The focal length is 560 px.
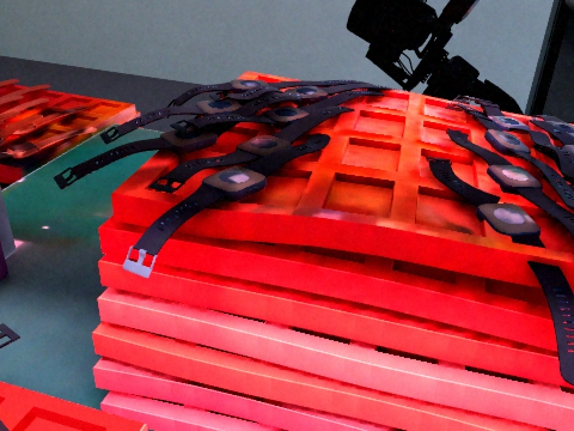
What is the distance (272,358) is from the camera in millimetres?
445

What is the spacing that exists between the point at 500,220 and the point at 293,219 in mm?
154

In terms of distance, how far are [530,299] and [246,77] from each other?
17.28 inches

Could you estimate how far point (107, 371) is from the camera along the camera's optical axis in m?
0.494

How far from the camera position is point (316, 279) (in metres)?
0.414

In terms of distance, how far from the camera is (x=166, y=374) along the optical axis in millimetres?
490

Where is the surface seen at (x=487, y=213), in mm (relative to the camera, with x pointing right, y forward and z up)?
(152, 417, 1)

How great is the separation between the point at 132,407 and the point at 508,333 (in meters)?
0.322

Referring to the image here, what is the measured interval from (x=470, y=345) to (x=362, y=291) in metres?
0.087

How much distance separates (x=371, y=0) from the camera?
2.814 feet

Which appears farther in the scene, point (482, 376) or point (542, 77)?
point (542, 77)

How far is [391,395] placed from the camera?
0.433 m

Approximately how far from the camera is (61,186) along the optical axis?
45.8 cm

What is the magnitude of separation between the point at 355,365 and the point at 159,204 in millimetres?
192

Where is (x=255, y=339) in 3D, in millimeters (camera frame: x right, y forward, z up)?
(-24, 441, -96)

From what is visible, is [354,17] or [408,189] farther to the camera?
[354,17]

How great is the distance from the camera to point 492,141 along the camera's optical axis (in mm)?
552

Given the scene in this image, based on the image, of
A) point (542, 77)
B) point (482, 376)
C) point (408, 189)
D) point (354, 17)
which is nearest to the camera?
point (482, 376)

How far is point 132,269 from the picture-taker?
1.251 feet

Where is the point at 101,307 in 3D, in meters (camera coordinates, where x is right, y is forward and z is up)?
(-0.153, 0.476, -0.076)

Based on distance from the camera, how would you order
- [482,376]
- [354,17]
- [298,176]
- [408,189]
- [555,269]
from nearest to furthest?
[555,269] < [482,376] < [408,189] < [298,176] < [354,17]

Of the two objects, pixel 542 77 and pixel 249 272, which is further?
pixel 542 77

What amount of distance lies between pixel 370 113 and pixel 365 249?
249 mm
